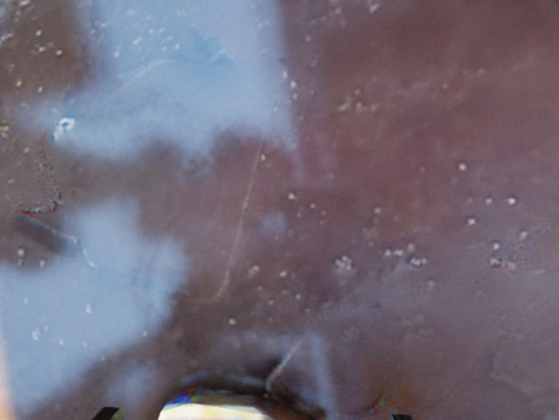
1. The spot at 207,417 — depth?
Estimated at 17.5 cm.
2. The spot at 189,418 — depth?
Estimated at 17.5 cm.
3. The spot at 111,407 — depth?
Estimated at 13.8 cm.
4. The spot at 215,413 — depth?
Estimated at 17.5 cm.
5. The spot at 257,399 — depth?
Estimated at 18.8 cm.
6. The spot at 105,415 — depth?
Estimated at 13.3 cm.
